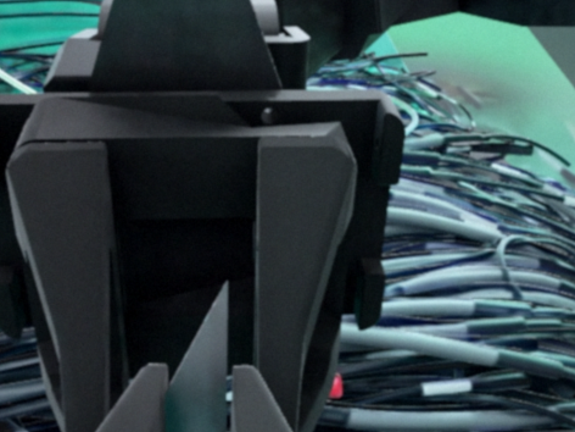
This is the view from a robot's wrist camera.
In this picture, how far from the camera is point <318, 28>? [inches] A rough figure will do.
Roughly 15 inches
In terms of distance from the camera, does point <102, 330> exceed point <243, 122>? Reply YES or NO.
NO
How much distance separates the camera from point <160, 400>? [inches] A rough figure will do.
Roughly 4 inches
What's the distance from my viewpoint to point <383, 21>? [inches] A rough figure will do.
Roughly 17 inches
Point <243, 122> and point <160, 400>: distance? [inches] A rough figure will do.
Roughly 4 inches
